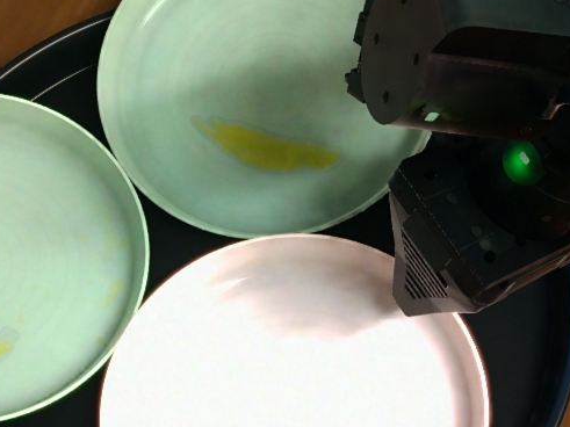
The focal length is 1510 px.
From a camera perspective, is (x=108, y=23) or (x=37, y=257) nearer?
(x=37, y=257)

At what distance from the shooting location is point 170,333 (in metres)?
0.761

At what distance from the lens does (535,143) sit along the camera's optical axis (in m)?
0.597

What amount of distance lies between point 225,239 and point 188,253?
21mm

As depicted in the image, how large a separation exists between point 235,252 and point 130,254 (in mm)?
59

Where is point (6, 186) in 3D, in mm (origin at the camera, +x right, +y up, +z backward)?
(-147, 14, -795)

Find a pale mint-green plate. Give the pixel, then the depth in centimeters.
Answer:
(23, 255), 77.8 centimeters

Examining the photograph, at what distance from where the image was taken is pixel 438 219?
623 millimetres

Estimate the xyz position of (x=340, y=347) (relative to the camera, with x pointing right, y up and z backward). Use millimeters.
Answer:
(28, -66, -751)

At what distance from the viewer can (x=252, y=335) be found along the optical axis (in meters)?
0.757

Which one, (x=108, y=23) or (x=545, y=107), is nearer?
(x=545, y=107)

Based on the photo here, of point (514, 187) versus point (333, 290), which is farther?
point (333, 290)

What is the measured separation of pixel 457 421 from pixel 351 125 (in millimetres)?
170

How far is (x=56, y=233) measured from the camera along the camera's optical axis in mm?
786

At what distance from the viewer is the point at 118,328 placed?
2.492ft

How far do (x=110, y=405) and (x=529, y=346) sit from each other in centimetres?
20.8

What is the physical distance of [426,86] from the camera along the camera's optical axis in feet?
1.738

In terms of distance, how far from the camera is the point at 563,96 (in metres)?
0.511
